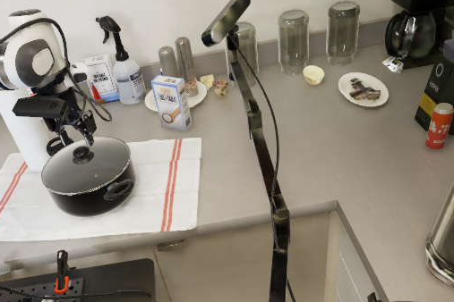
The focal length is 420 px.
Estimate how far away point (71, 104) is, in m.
1.009
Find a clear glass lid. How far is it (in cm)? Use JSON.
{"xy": [85, 174], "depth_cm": 108.8}
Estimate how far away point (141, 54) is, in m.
1.581
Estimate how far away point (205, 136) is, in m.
1.345
